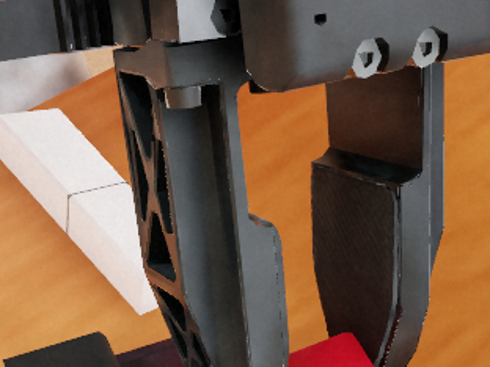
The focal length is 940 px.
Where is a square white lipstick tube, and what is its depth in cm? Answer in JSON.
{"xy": [104, 220], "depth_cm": 29.3}
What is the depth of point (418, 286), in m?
0.17
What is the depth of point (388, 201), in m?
0.16
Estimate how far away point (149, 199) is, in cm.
15.4
